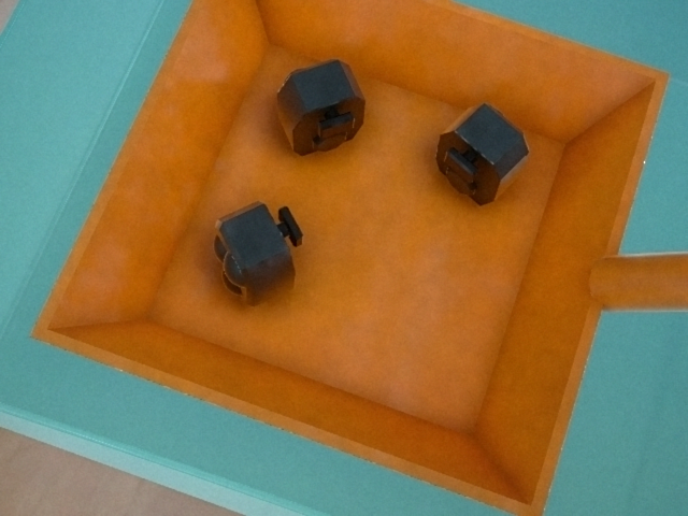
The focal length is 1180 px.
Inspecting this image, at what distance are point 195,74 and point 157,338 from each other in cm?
7.6

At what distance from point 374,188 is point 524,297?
0.172 feet

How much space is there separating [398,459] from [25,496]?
0.098m

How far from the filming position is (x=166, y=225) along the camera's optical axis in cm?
32.3

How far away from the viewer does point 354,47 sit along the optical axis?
34.7cm

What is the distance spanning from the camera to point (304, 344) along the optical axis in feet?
1.044

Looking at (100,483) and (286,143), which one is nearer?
(100,483)

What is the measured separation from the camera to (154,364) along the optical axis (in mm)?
294

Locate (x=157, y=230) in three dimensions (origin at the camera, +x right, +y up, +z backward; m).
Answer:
(-0.051, 0.007, -0.321)

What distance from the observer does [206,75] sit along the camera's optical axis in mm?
333

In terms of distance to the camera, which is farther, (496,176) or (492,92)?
(492,92)

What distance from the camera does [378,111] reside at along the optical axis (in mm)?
346

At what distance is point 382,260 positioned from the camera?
12.94 inches

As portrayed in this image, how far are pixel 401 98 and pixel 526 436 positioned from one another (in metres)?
0.109

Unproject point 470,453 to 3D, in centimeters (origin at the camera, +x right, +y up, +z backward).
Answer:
(3.2, -5.0, -30.2)

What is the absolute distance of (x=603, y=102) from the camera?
337 millimetres

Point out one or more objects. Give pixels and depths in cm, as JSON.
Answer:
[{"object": "black block", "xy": [329, 91], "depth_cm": 31.8}]
